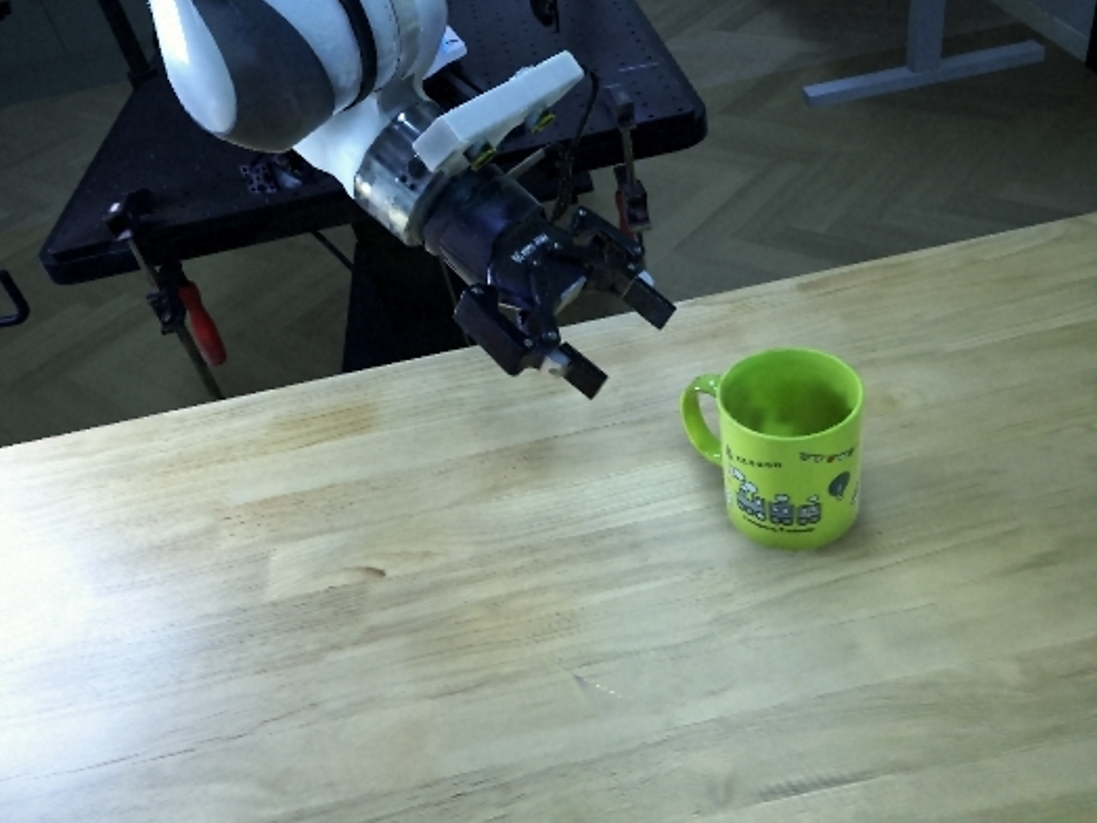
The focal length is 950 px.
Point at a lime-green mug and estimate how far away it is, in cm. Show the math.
Pixel: (775, 398)
Edge pixels: (772, 349), (772, 548)
Apparent size = 548 - 349 = 199 px
Physical size ≈ 12.4 cm
Distance = focal length × physical size / apparent size = 950 × 12.4 / 199 = 59.2 cm
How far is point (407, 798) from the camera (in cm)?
50.6
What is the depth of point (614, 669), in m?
0.547
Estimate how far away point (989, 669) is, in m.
0.509
